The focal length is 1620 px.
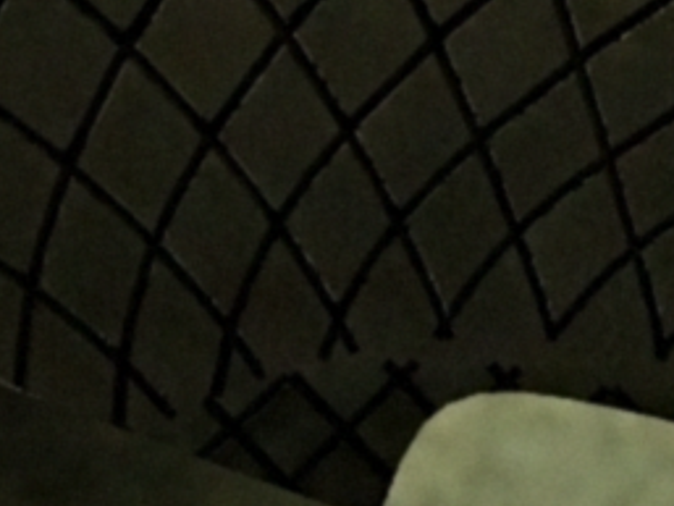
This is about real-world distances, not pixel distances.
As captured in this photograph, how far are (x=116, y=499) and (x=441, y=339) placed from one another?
0.098m

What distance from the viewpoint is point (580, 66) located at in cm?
10.6

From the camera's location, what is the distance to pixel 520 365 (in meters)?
0.130

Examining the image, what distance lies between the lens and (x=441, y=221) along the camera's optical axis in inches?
5.19

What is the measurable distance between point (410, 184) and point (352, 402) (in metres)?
0.019

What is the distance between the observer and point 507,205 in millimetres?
120

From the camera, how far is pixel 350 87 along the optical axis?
134 millimetres

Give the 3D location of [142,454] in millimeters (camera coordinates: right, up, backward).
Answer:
(-4, -4, -31)

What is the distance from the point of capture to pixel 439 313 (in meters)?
0.125

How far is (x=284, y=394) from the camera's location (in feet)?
0.412

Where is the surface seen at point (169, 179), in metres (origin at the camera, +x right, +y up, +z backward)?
(-0.013, 0.006, -0.129)

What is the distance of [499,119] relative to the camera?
11.2cm

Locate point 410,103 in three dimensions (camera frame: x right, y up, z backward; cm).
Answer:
(0.6, 1.2, -13.4)

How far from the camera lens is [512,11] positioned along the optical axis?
13.8cm
